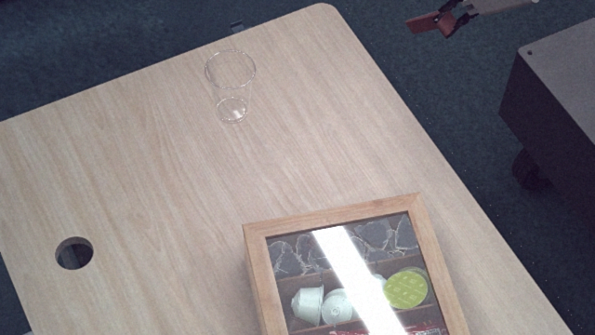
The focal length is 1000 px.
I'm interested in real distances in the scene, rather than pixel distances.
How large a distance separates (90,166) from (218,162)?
0.579 ft

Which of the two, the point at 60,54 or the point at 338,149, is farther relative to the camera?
the point at 60,54

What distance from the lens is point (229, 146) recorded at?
4.620 feet

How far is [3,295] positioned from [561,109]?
1143 millimetres

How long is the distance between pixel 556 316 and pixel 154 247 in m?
0.524

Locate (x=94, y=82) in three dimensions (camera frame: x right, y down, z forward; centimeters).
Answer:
(-46.9, -19.6, 231.7)

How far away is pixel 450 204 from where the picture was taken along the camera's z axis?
136.3 cm

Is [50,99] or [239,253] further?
[50,99]

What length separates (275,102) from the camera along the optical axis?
1453 millimetres

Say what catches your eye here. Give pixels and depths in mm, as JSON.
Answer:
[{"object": "clear plastic cup", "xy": [221, 73], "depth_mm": 1412}]

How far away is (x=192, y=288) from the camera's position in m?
1.282

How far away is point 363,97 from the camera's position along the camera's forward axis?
1463 mm

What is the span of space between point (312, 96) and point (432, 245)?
339mm

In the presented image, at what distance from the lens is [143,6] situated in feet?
8.049

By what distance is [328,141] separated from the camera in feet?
4.647

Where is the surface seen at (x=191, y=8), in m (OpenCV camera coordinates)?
(-0.260, -0.387, 2.452)

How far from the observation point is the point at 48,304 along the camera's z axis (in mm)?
1265

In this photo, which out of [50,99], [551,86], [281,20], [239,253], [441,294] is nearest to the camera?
[441,294]
